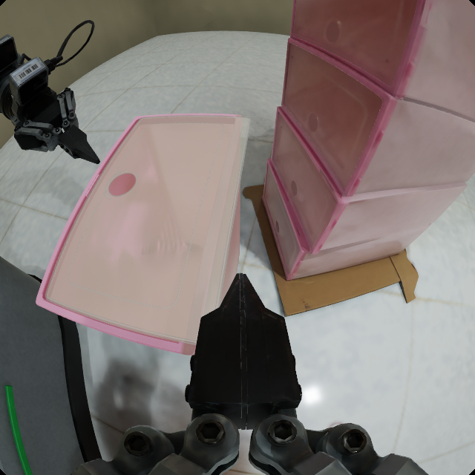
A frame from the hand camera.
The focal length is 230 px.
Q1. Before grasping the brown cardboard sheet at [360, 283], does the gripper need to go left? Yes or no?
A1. No.

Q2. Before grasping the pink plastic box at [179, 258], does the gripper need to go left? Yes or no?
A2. Yes.

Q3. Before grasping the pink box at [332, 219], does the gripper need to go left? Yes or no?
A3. No.

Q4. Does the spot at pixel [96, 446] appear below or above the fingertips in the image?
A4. Below.

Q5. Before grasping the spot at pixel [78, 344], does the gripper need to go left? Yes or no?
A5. Yes.

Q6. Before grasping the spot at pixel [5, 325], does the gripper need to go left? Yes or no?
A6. Yes.

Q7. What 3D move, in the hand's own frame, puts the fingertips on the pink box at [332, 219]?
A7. Right by 0.104 m, down by 0.026 m, forward by 0.141 m.

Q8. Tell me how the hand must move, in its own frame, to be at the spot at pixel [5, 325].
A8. Left by 0.277 m, down by 0.104 m, forward by 0.014 m.

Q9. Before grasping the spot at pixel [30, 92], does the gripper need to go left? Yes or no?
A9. Yes.

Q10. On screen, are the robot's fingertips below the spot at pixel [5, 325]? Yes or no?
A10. No.

